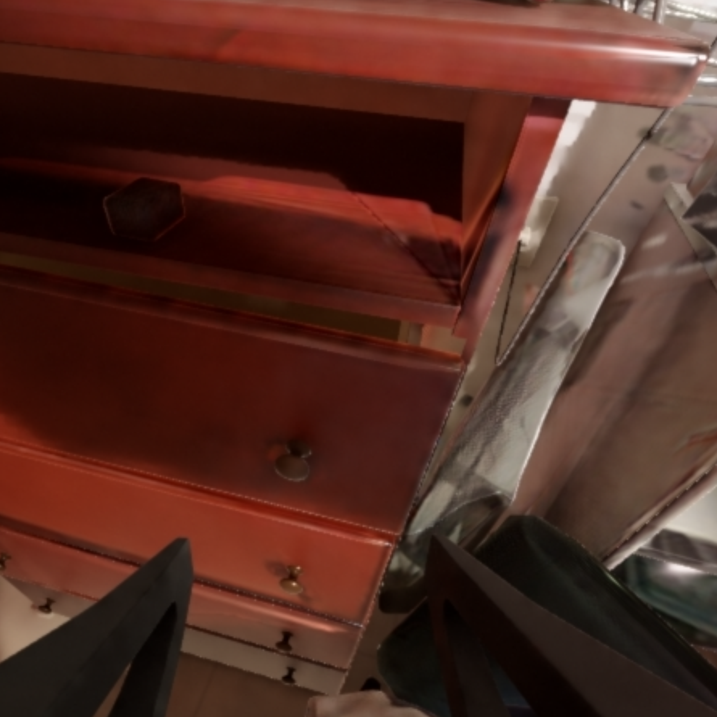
### Checking: how far is the red drawer at (208, 601) from my camera right now?
Around 596 mm

### Taking depth into account, what's the distance between the point at (313, 680) and the red drawer at (208, 601)?
Around 340 mm

### Could you work out the distance between the point at (42, 497) and the point at (165, 485)?
Around 200 mm

### Let me check the distance from the point at (282, 667) to the point at (508, 400).
Around 646 mm

